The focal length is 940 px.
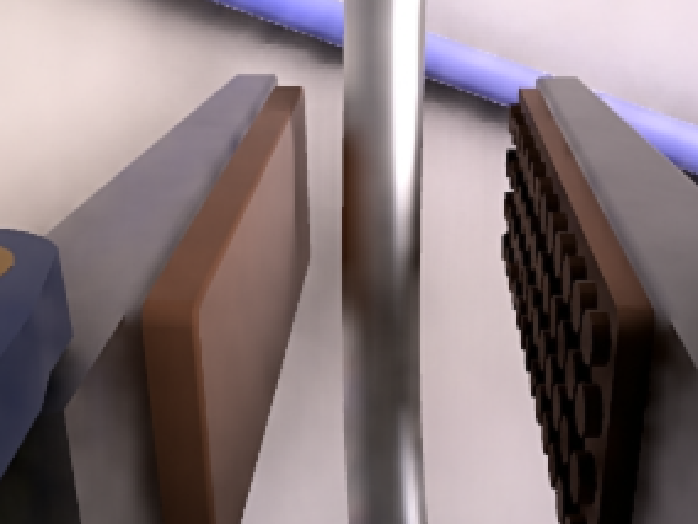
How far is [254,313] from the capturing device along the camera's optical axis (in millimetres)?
69

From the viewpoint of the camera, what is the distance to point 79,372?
4.3 cm

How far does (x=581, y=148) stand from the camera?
74mm

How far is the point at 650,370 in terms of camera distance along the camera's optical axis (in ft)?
0.17

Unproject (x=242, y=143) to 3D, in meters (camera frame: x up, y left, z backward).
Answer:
(0.010, 0.009, -0.079)

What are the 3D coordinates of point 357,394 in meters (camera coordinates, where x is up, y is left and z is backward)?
(-0.013, -0.001, -0.090)

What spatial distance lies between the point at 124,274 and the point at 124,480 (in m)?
0.01

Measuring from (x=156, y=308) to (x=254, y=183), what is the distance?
0.067ft

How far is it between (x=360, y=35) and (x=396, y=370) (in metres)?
0.03

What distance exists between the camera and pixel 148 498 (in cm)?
5.3

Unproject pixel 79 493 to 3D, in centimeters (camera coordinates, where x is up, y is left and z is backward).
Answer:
(-1.0, 1.2, -4.2)

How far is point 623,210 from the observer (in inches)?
2.39

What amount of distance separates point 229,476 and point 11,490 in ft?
0.07

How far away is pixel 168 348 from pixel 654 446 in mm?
27

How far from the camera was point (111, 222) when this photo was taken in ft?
0.20

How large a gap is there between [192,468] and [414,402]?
0.129ft

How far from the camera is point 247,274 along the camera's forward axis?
0.07 metres

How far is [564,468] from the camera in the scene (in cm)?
6.4
